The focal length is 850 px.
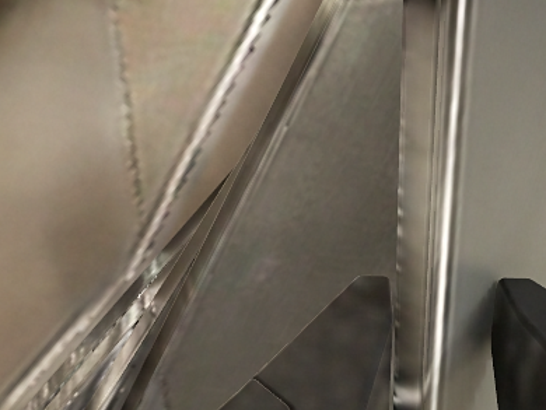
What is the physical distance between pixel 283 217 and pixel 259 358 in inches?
1.10

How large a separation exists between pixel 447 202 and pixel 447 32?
0.059 ft

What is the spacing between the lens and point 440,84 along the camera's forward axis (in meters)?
0.075

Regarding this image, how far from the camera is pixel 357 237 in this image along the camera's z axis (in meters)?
0.151

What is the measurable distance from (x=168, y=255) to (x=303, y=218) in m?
0.024

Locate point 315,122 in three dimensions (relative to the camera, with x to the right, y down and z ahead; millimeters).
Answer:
(7, -13, 136)

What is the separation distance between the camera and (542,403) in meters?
0.082

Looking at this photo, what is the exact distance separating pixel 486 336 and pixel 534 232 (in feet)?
0.054

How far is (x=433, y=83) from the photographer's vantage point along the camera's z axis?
0.246 feet

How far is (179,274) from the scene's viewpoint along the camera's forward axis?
140mm

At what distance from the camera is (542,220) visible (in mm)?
115

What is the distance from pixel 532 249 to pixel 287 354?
0.162 feet

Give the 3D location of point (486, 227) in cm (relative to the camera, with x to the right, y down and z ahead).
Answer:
(2.4, 0.3, 9.6)

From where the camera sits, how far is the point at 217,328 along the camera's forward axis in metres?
0.143

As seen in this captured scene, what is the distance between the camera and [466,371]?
4.09 inches

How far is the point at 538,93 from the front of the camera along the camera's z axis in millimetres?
99

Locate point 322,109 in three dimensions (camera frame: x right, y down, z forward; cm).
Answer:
(0.8, -1.5, 13.5)
